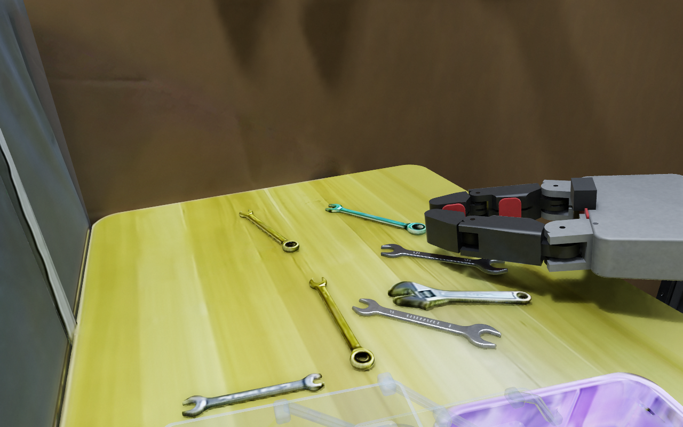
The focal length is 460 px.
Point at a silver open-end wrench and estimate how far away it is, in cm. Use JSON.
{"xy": [471, 334], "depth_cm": 46.0}
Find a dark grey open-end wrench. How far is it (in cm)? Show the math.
Pixel: (403, 252)
Endpoints: (393, 251), (507, 269)
Size in the image = √((507 - 393)² + (269 - 251)²) = 115 px
Physical size ≈ 14.4 cm
Distance = focal length × physical size / size in the image = 460 × 14.4 / 115 = 57.6 cm
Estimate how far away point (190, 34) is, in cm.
71.8
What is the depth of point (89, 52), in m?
0.677
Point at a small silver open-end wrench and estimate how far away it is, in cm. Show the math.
Pixel: (200, 403)
Endpoints: (195, 405), (312, 381)
Size in the image = √((312 - 195)² + (405 - 381)²) = 119 px
Physical size ≈ 10.1 cm
Distance = focal length × physical size / size in the image = 460 × 10.1 / 119 = 39.0 cm
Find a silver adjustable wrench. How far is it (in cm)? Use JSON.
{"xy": [406, 298], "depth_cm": 51.0}
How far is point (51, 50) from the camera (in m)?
0.659
